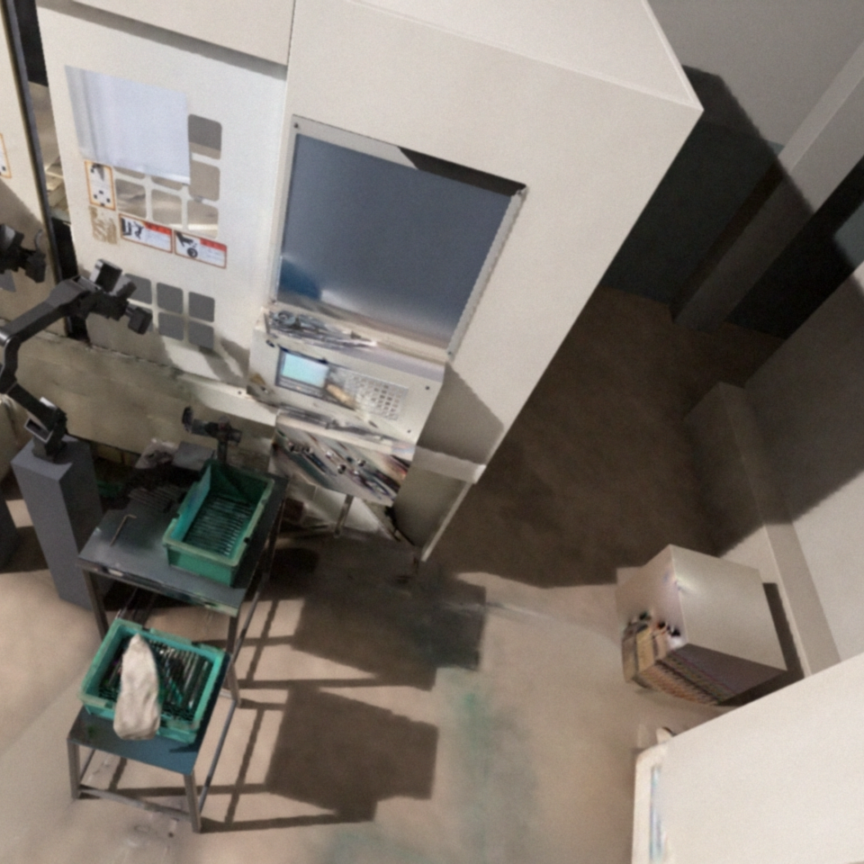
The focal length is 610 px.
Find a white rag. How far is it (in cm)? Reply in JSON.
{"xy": [138, 671], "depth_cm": 148.2}
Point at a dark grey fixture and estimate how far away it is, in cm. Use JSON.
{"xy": [219, 433], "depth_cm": 171.2}
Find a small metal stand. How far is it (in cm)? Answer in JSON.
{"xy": [179, 759], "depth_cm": 151.0}
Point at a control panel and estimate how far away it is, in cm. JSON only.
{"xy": [324, 385], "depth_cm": 171.6}
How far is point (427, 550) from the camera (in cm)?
245.2
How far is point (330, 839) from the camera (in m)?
1.940
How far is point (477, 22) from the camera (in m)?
1.204
